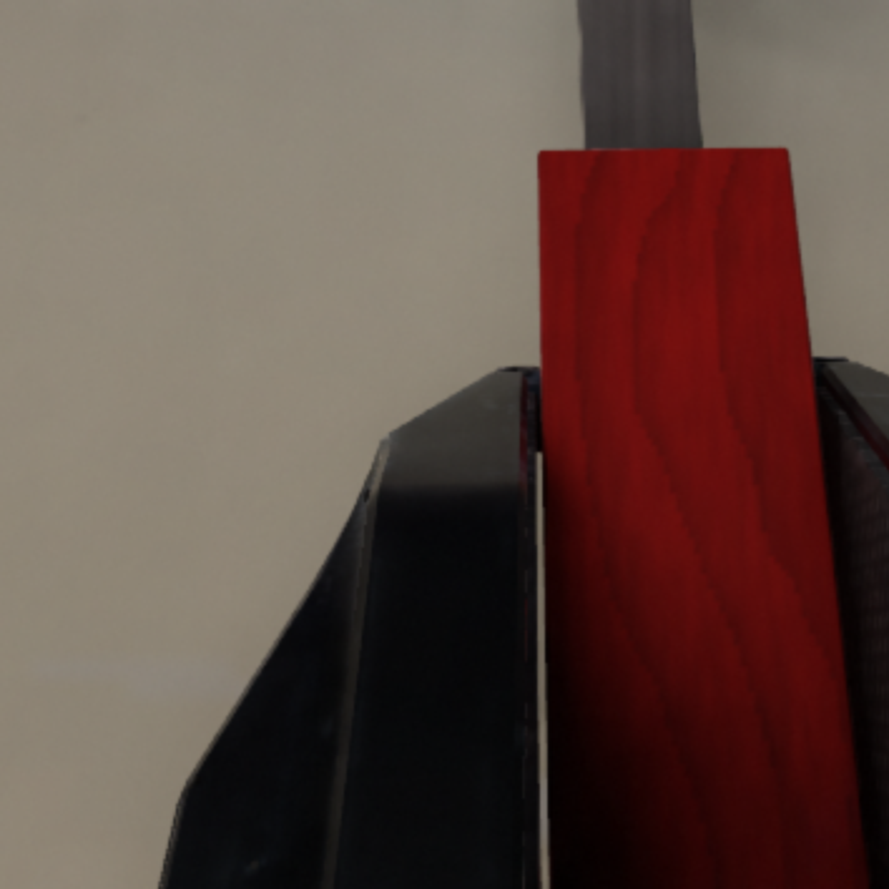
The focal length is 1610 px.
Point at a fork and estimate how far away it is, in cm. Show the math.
Location: (732, 721)
Endpoints: (542, 455), (823, 450)
Size in the image = sqrt((823 - 542)^2 + (455 - 450)^2) = 281 px
Real size ≈ 1.6 cm
Distance = focal length * real size / size in the image = 1610 * 1.6 / 281 = 9.2 cm
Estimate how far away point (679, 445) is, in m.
0.09
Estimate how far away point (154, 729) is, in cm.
13.8
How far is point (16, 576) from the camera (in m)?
0.14
